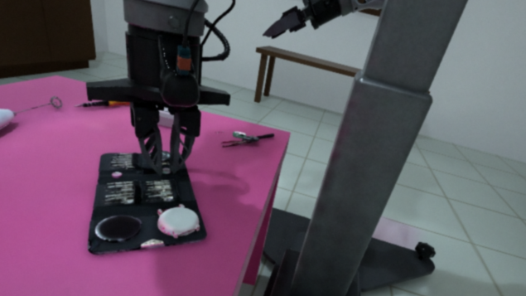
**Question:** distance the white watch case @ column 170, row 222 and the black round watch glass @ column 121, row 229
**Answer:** Around 4.5 cm.

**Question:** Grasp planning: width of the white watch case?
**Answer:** Around 4.1 cm.

